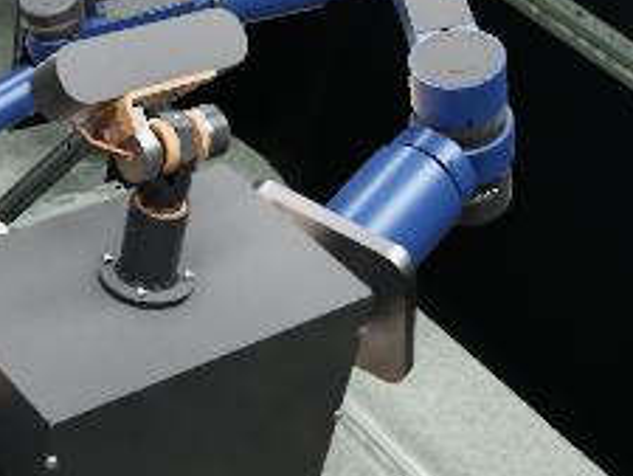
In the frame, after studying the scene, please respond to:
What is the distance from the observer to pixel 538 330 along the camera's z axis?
308.4cm

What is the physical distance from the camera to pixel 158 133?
3.634 ft

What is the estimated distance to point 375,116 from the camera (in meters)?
3.282

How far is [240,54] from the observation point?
1154mm

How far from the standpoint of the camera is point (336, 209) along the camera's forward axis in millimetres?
1401

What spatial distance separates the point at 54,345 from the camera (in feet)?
3.672

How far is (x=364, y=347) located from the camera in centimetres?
141.9
